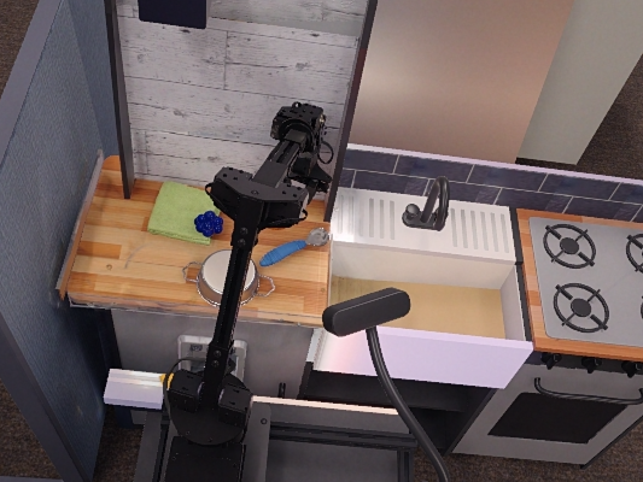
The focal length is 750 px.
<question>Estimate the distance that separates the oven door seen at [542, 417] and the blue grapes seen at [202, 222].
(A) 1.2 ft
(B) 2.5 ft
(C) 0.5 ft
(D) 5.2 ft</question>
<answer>B</answer>
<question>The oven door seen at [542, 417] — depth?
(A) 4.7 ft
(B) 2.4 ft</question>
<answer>A</answer>
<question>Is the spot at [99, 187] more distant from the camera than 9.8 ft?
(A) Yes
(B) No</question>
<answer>B</answer>
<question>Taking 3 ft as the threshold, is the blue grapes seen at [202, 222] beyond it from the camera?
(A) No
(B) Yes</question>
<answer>B</answer>
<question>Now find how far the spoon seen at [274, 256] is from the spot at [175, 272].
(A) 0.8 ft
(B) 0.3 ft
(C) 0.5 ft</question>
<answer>C</answer>
